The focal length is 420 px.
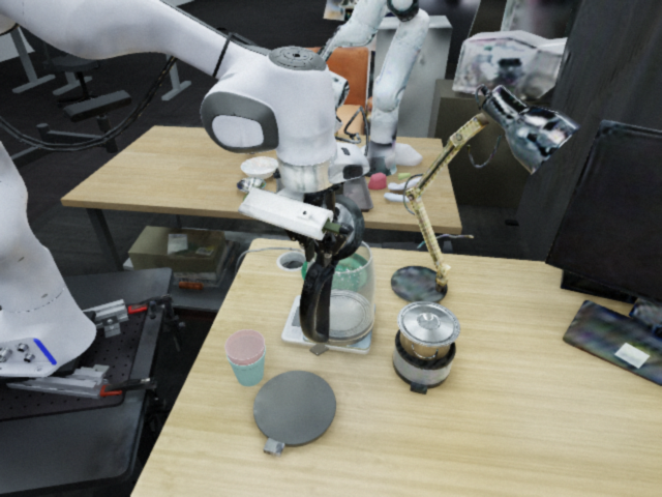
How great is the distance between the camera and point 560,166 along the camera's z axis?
6.900 ft

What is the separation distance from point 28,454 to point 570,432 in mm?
1005

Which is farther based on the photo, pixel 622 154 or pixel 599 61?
pixel 599 61

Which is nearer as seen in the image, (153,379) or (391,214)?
(153,379)

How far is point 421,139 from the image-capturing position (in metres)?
2.144

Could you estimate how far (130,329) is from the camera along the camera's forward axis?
1009 millimetres

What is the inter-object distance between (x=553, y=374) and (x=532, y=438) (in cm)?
17.5

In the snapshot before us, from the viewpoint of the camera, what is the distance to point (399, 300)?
1068 mm

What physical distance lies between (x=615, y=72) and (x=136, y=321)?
193.3 cm

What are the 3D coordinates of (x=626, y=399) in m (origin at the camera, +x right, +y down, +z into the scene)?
(0.594, 0.303, 0.846)

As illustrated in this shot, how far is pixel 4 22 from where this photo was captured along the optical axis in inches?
22.61

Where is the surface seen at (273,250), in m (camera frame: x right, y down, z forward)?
(-0.169, 0.005, 1.236)

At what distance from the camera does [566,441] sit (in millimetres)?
774

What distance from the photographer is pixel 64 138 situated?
1149mm

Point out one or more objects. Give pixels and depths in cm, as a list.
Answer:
- pink cup (239, 352): 87.0 cm
- brown carton (193, 252): 204.8 cm
- white bowl (256, 169): 183.1 cm
- silver pot (409, 346): 83.0 cm

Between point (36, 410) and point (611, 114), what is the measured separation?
2074mm

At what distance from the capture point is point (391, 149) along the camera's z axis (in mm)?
1767

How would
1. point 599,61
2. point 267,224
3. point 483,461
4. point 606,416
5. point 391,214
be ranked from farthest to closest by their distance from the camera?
point 267,224, point 599,61, point 391,214, point 606,416, point 483,461
